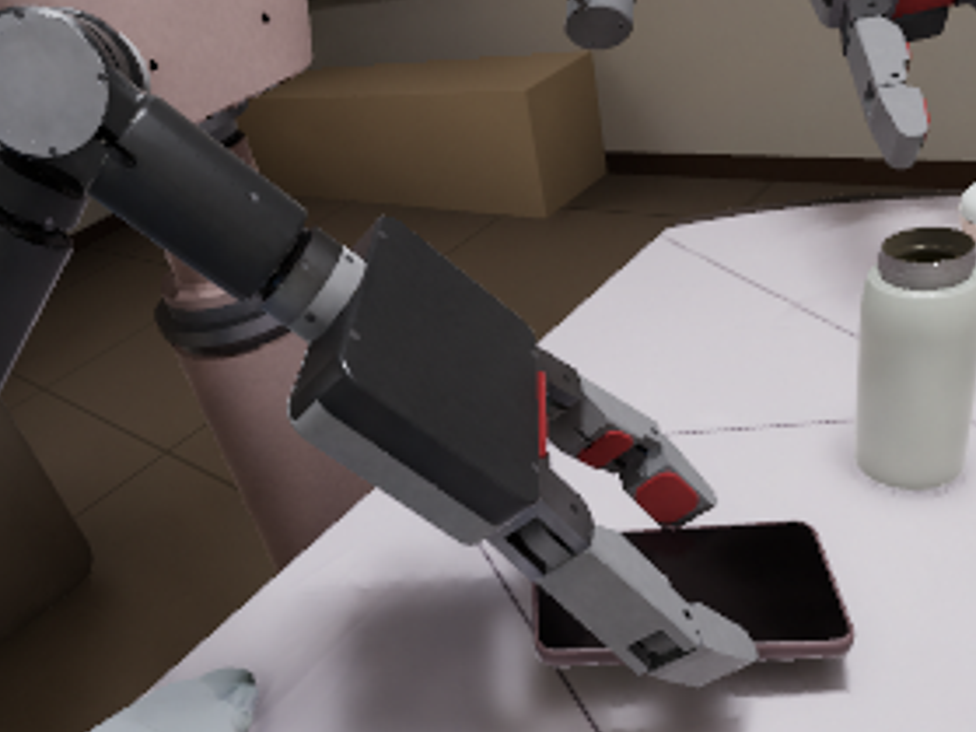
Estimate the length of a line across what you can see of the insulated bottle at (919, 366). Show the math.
Real span: about 16.7 cm
Endpoints: (914, 490), (926, 227)
Span in the image = sqrt((926 - 914)^2 + (490 - 227)^2) = 263 px
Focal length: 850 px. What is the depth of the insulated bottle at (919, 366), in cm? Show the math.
Distance from the camera = focal length * real span / span in the image = 850 * 16.7 / 263 = 54.0 cm
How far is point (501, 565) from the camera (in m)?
0.600
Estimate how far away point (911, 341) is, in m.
0.499
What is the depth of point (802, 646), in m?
0.444
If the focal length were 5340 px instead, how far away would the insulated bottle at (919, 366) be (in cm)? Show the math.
Distance from the camera = focal length * real span / span in the image = 5340 * 16.7 / 263 = 339.1 cm
